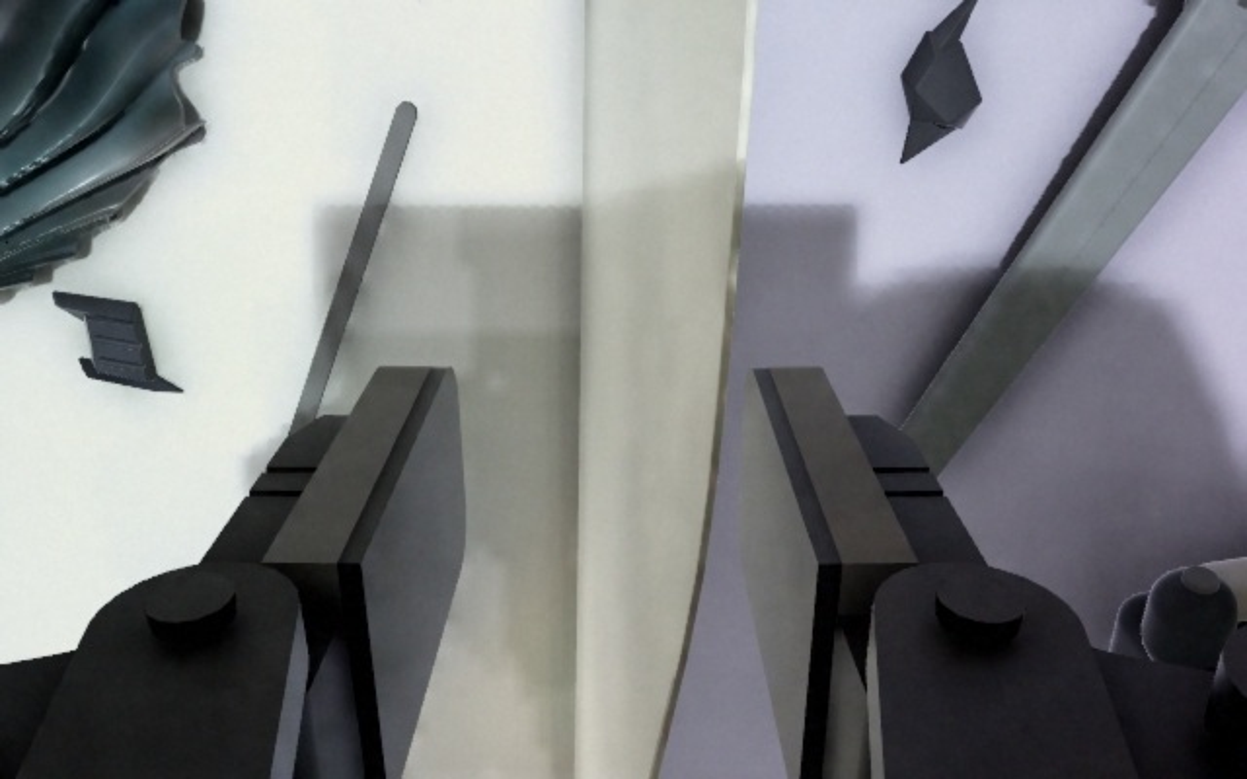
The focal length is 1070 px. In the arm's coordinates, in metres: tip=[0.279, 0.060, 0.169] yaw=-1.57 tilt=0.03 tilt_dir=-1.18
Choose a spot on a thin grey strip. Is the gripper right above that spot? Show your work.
Thin grey strip: pixel (304, 417)
Where the gripper would land: (597, 236)
Error right in the picture: about -0.057 m
Error up in the picture: about -0.038 m
Picture right, in the arm's axes = (cos(yaw), sin(yaw)) = (cos(-1.57), sin(-1.57)) = (0.001, -1.000)
Picture up, in the arm's axes = (-sin(yaw), cos(yaw)) = (1.000, 0.001)
Move = error right * picture right + error up * picture up = -0.057 * (0.001, -1.000) + (-0.038) * (1.000, 0.001) = (-0.038, 0.057) m
New position = tip + move = (0.279, 0.060) + (-0.038, 0.057) = (0.241, 0.117) m
Distance to move = sqrt((-0.038)^2 + 0.057^2) = 0.069 m
Lined up (within 0.02 m)? 0.069 >= 0.02, so no
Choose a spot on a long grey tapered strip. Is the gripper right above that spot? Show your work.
Long grey tapered strip: pixel (1189, 51)
Where the gripper would land: (597, 236)
Error right in the picture: about 0.096 m
Error up in the picture: about 0.031 m
Picture right, in the arm's axes = (cos(yaw), sin(yaw)) = (cos(-1.57), sin(-1.57)) = (0.001, -1.000)
Picture up, in the arm's axes = (-sin(yaw), cos(yaw)) = (1.000, 0.001)
Move = error right * picture right + error up * picture up = 0.096 * (0.001, -1.000) + 0.031 * (1.000, 0.001) = (0.031, -0.096) m
New position = tip + move = (0.279, 0.060) + (0.031, -0.096) = (0.310, -0.036) m
Distance to move = sqrt(0.031^2 + (-0.096)^2) = 0.101 m
Lined up (within 0.02 m)? 0.101 >= 0.02, so no
